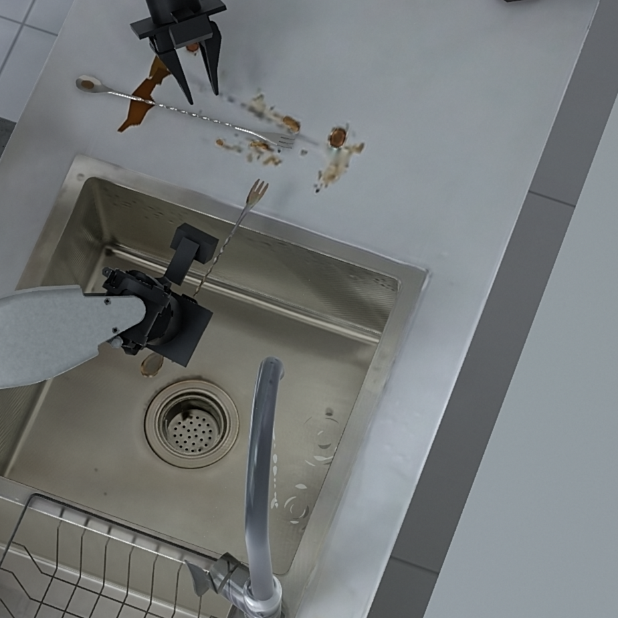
> Camera distance of the twisted spoon fork utensil seen at (x=250, y=203)? (in metres)
Depth: 3.00 m.
> which is nearer, point (x=139, y=285) or the sink drain strainer seen at (x=175, y=413)
That's point (x=139, y=285).
> What depth does the camera see point (x=123, y=325) at? (in metres)
Looks like 2.70 m.
> What distance separates the grey gooseneck faucet seen at (x=245, y=588) from the camera? (in metres)
Roughly 2.79 m from the viewpoint.
